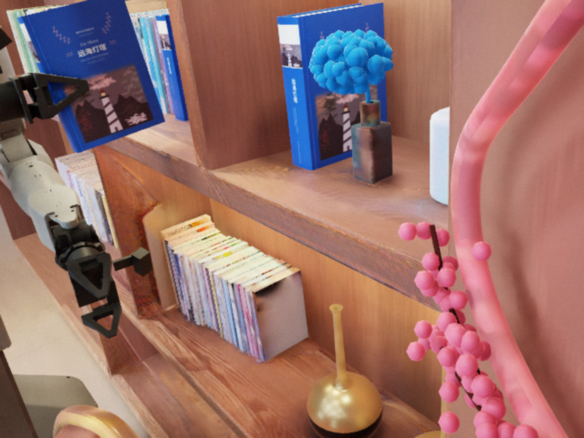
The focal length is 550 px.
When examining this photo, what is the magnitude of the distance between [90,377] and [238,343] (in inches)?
49.33

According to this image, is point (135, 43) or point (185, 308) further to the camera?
point (185, 308)

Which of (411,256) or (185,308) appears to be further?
(185,308)

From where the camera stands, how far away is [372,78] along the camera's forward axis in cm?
64.1

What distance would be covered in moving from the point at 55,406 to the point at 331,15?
4.495 feet

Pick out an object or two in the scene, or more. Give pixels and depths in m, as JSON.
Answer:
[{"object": "dark vase", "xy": [372, 130], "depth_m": 0.689}, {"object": "blue book", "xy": [109, 101], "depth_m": 0.883}, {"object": "artificial blue flower", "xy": [370, 60], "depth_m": 0.629}, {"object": "gold ornament", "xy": [348, 407], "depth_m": 1.008}, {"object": "paperback", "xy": [153, 49], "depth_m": 1.185}, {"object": "pink ring decoration", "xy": [504, 356], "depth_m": 0.325}]

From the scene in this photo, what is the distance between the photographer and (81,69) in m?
0.849

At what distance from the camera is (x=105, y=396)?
7.234ft

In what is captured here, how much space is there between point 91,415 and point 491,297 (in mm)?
672

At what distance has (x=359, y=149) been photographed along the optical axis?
714 millimetres

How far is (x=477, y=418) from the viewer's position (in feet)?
0.999

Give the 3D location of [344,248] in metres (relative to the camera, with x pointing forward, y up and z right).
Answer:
(0.628, -0.034, 0.060)

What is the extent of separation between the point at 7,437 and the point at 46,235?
60.2 centimetres

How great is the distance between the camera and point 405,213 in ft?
2.074

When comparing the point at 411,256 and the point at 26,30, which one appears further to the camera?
the point at 26,30

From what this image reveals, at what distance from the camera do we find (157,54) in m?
1.192

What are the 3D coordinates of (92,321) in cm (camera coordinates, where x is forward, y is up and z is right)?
(92.5, -17.4, -33.7)

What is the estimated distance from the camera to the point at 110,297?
95.0 centimetres
